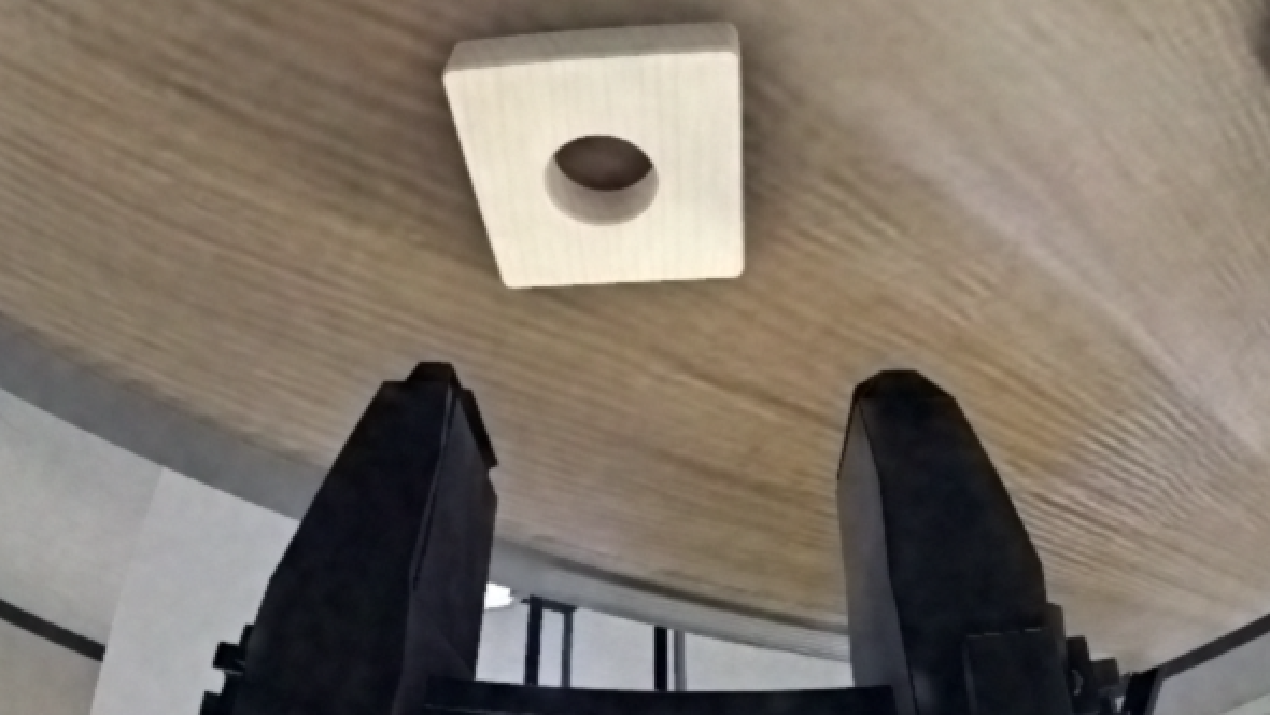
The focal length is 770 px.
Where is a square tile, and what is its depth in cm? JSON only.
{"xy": [556, 89], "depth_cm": 10.5}
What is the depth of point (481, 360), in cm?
16.3
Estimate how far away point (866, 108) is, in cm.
12.0
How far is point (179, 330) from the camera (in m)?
0.152
